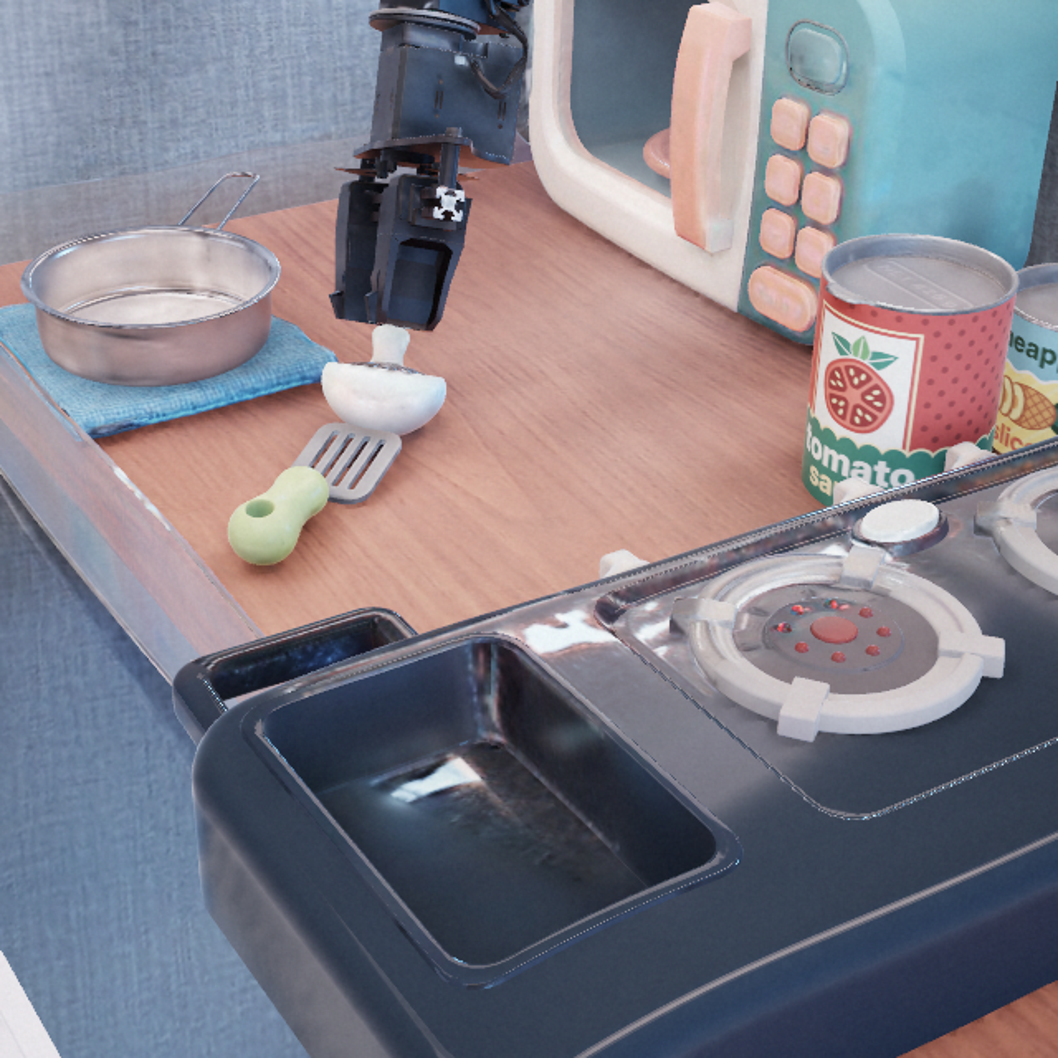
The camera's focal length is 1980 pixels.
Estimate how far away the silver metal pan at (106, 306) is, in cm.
77.0
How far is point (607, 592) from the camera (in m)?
0.556
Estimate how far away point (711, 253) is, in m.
0.823
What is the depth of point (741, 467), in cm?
71.4
